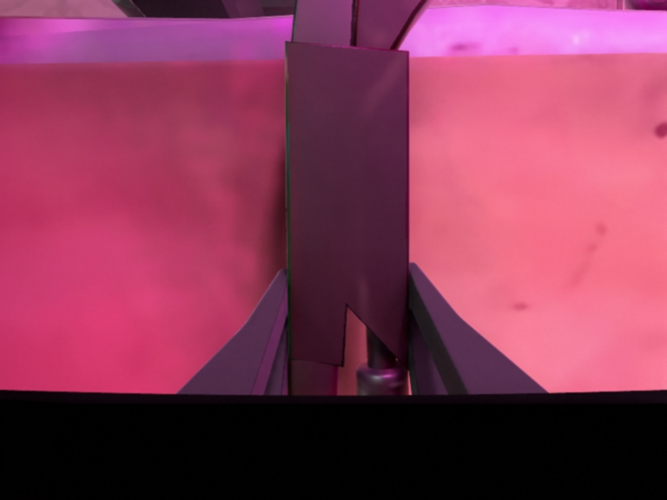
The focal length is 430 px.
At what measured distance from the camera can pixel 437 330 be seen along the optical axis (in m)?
0.101

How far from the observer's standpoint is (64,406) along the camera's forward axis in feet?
0.082

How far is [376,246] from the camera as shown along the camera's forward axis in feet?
0.424

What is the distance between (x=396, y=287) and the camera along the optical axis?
5.10 inches

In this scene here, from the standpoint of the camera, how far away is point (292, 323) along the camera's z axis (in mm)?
130

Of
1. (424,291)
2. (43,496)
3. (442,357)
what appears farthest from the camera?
(424,291)

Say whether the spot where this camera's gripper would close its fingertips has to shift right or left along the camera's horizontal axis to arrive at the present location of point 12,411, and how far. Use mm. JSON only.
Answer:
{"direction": "left", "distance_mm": 20}

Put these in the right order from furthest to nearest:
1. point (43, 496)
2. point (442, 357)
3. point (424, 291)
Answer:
point (424, 291)
point (442, 357)
point (43, 496)

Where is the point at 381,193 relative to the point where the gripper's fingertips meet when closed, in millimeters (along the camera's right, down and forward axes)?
(10, -26, -15)

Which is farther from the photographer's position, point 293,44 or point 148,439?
point 293,44

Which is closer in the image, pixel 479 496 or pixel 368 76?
pixel 479 496

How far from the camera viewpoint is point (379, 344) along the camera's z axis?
0.440 ft

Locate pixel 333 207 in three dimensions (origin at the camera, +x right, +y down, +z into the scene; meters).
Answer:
(0.000, -0.013, 0.129)

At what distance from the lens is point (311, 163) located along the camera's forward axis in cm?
12.8

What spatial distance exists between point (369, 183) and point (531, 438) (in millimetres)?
108

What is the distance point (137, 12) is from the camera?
823mm

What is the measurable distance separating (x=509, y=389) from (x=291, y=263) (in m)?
0.070

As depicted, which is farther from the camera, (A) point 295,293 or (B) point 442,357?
(A) point 295,293

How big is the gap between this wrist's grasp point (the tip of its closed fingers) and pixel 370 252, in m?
0.018

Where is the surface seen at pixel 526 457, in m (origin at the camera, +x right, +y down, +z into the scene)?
(0.011, 0.012, 0.024)

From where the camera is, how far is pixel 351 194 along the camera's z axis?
12.8cm

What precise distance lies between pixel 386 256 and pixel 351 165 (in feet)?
0.096

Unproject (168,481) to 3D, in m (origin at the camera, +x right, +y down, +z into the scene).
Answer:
(-0.009, 0.013, 0.024)

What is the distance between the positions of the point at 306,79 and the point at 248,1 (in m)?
0.584

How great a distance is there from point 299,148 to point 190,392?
7.5 cm

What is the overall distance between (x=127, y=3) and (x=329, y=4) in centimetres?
86.3

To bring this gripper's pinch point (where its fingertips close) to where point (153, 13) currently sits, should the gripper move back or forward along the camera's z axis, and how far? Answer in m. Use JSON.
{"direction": "forward", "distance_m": 0.378}
